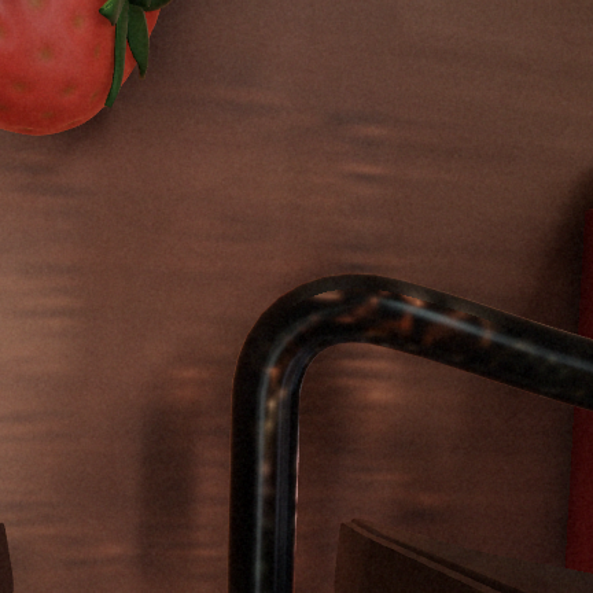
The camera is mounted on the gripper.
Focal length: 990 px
Is the surface at <586, 498> within 40 mm of the gripper's line of approach? Return a boolean.
Answer:
false
Does the surface at <390, 483> sit on the left-hand side of the gripper in this picture? Return a boolean.
Answer:
false
Is the gripper going to be short of the surface at <586, 498> even after moving 70 mm in the direction it points? Return a boolean.
Answer:
false
